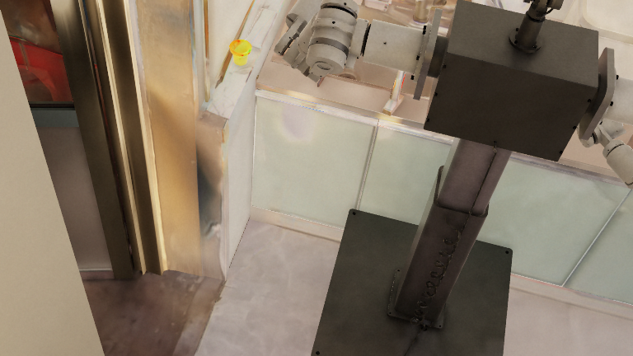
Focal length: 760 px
(1) closest to cam between the metal door jamb at (117, 59) and the yellow container at (241, 47)?
A) the metal door jamb
B) the yellow container
Solution: A
(2) depth of the surface at (141, 170) relative to the surface at (568, 32), how much more
A) 65 cm
B) 113 cm
C) 197 cm
Solution: A
(3) Depth to the surface at (110, 124), please.
A) 208 cm
B) 294 cm
Solution: A
(4) i need the depth for the surface at (321, 333)
A) 71 cm
B) 39 cm
C) 128 cm
D) 232 cm
Solution: D
